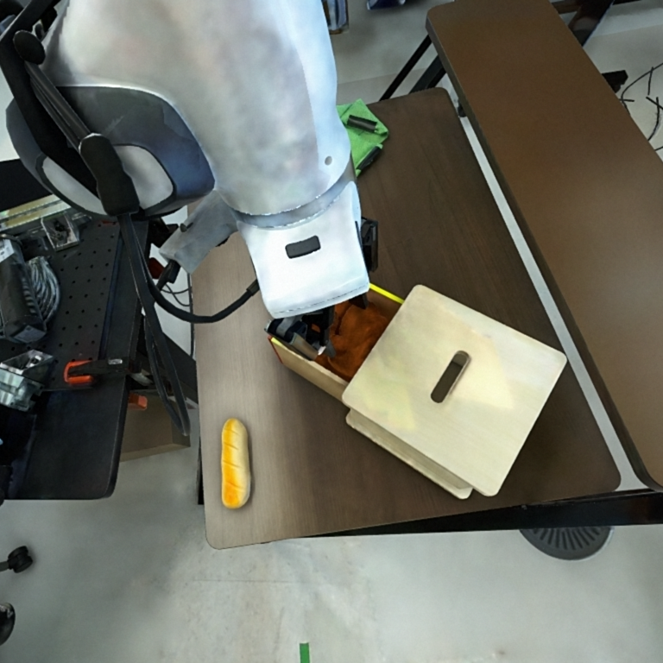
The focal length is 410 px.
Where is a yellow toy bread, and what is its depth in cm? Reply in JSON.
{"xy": [236, 440], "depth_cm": 48.0}
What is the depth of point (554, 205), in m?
0.413
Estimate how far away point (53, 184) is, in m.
0.223
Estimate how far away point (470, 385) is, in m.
0.374
